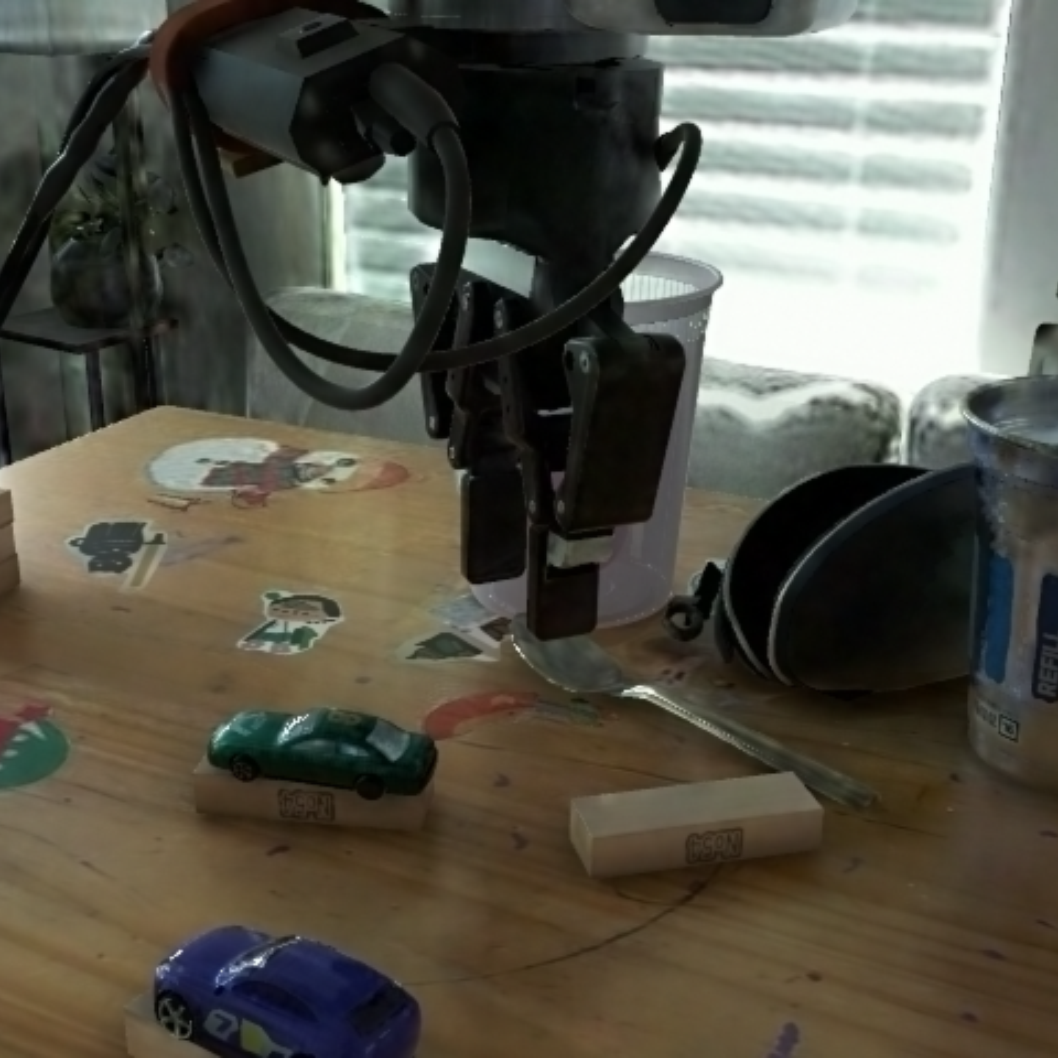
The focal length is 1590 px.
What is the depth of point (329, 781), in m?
0.50
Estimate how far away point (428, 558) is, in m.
0.73
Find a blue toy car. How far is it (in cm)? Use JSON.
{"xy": [252, 1015], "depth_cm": 37.5}
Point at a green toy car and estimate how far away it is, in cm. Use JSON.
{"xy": [386, 752], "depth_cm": 50.0}
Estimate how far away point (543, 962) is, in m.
0.45
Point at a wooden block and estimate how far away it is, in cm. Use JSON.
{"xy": [682, 843], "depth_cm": 48.5}
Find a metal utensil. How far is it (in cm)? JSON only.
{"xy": [587, 657], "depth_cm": 61.8}
